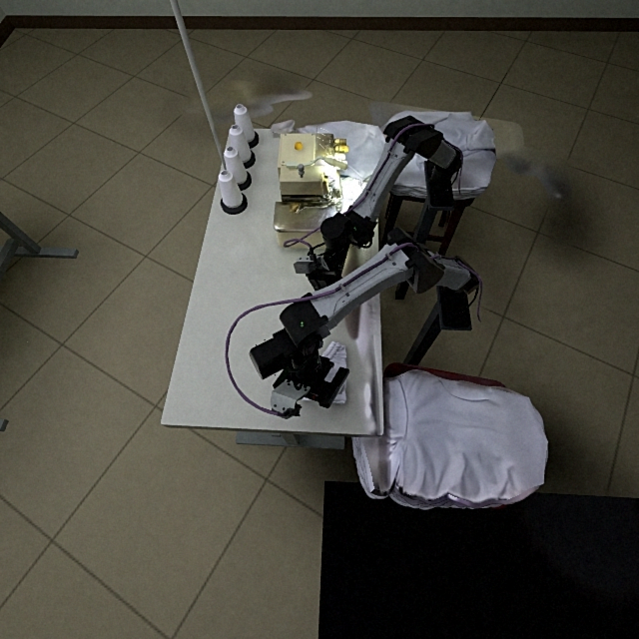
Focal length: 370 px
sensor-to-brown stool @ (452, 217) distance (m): 1.64
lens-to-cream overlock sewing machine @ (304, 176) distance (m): 0.96
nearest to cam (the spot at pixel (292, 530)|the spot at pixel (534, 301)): spot at pixel (292, 530)
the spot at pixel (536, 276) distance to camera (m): 1.91
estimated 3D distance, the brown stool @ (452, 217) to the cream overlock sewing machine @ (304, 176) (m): 0.94
